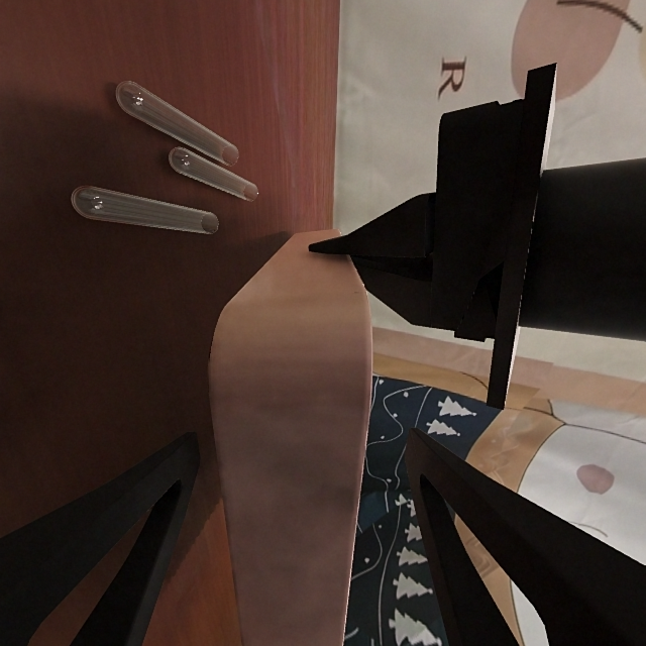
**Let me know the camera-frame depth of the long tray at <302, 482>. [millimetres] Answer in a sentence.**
The long tray at <302, 482> sits 86 mm from the camera.

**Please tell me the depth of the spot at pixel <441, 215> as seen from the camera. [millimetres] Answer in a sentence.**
Looking through the camera, the spot at pixel <441, 215> is about 98 mm away.

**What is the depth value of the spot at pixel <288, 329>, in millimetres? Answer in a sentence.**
The spot at pixel <288, 329> appears at a camera distance of 78 mm.

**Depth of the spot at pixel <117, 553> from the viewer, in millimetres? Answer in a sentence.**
From where the picture was taken, the spot at pixel <117, 553> is about 144 mm away.

